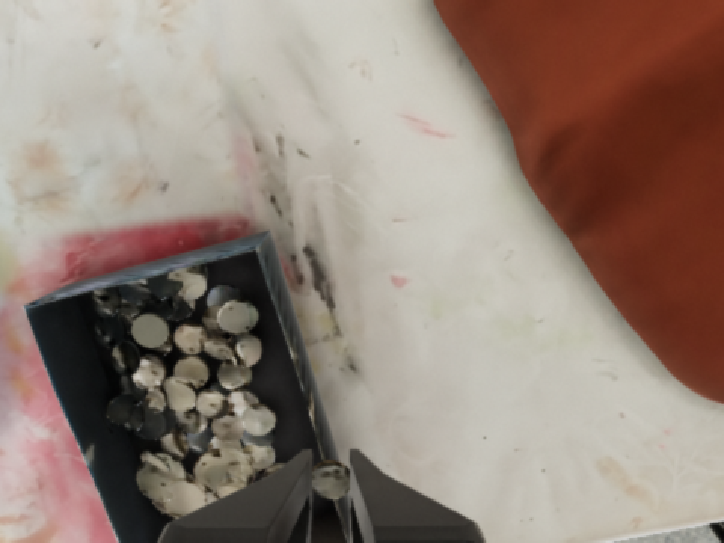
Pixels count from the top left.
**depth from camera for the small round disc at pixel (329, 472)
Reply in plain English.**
165 millimeters from the camera.

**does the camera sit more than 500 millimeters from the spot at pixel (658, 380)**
No.

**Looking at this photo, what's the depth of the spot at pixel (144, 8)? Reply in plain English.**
182 millimeters from the camera.

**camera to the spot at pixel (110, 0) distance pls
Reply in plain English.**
The spot at pixel (110, 0) sits about 181 millimeters away.

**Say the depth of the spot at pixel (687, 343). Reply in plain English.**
Close to 208 millimeters.

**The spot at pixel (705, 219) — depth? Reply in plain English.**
I'd estimate 197 millimeters.

